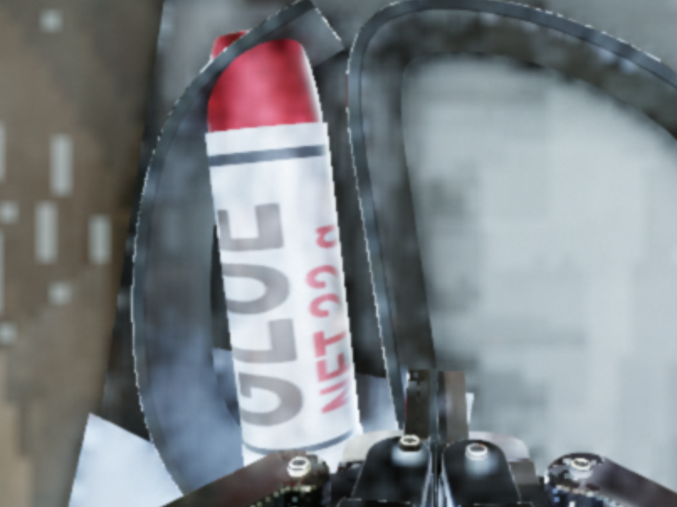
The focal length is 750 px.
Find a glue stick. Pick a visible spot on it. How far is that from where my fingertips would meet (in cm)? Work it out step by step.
Where the fingertips would meet: at (435, 412), depth ~ 18.4 cm
Glue stick: at (251, 141), depth ~ 20.4 cm
Forward = object depth - fingertip depth = 20.4 - 18.4 = 2.0 cm
Right of the fingertips ~ -5.0 cm
Down from the fingertips ~ -6.8 cm
Distance = sqrt(forward**2 + right**2 + down**2) = sqrt(2.0**2 + (-5.0)**2 + (-6.8)**2) = 8.7 cm
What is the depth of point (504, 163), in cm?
23.8
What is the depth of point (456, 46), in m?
0.225
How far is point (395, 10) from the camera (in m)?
0.201
